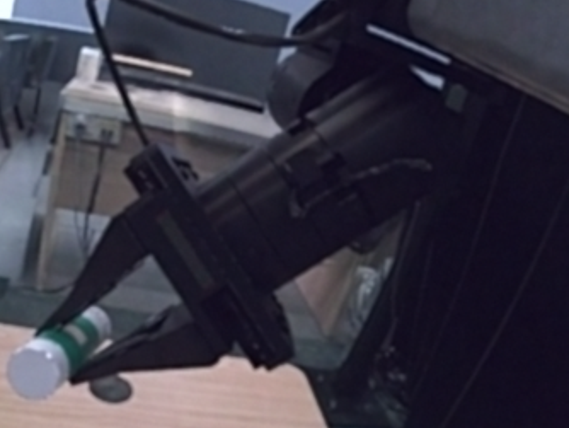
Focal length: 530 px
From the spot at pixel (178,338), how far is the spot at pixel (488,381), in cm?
135.7
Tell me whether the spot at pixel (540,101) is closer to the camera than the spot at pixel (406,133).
no
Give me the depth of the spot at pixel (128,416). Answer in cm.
48.1
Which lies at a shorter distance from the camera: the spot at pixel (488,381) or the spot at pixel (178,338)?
spot at pixel (178,338)
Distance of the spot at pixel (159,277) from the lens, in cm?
205.6
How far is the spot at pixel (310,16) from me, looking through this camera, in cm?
20.8
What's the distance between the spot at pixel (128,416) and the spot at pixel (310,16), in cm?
42.8
